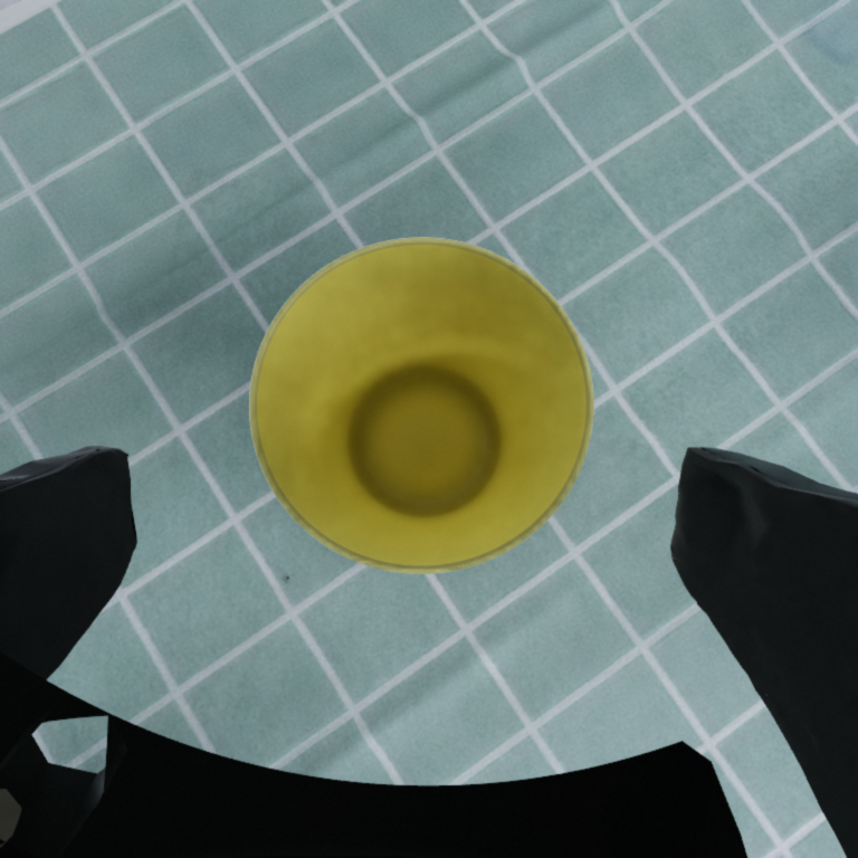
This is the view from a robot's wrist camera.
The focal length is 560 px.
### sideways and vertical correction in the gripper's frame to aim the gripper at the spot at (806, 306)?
You'd move 14.6 centimeters right and 1.8 centimeters up.

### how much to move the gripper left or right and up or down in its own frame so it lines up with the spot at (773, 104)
It's 14.2 centimeters right and 9.3 centimeters up in the gripper's frame.

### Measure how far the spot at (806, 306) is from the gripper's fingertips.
The gap is 19.1 centimeters.

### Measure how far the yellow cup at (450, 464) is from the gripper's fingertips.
The gap is 9.8 centimeters.

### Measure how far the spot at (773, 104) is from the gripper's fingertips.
The gap is 23.4 centimeters.

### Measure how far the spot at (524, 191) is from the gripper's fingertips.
The gap is 16.2 centimeters.

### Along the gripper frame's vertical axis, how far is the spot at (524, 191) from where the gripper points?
The gripper's vertical error to the spot at (524, 191), expressed in its own frame, is 6.0 centimeters up.

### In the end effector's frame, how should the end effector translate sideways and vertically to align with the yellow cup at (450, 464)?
Move 1.1 centimeters right and 3.4 centimeters down.

